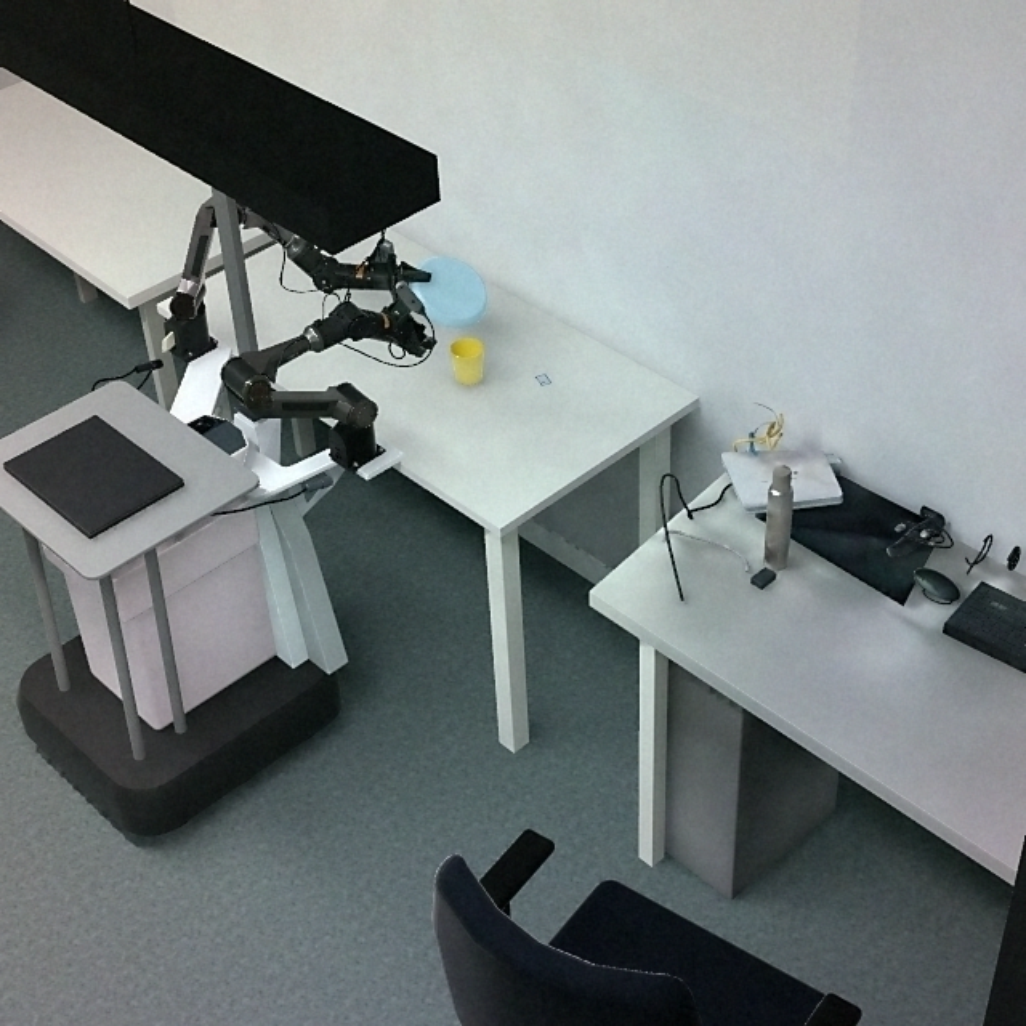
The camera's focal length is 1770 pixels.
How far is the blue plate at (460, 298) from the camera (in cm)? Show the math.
True size ≈ 17.7 cm
Opposite edges: (431, 258), (471, 325)
Size in the image = √((471 - 431)² + (325 - 258)²) = 78 px
Depth = focal length × true size / size in the image = 1770 × 17.7 / 78 = 401.7 cm
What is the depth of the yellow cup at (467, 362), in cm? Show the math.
True size ≈ 10.3 cm
Opposite edges: (467, 338), (467, 384)
Size in the image = 384 - 338 = 46 px
Depth = focal length × true size / size in the image = 1770 × 10.3 / 46 = 396.3 cm
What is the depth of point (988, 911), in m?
3.701
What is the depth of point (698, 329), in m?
3.751
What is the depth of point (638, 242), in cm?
375.7
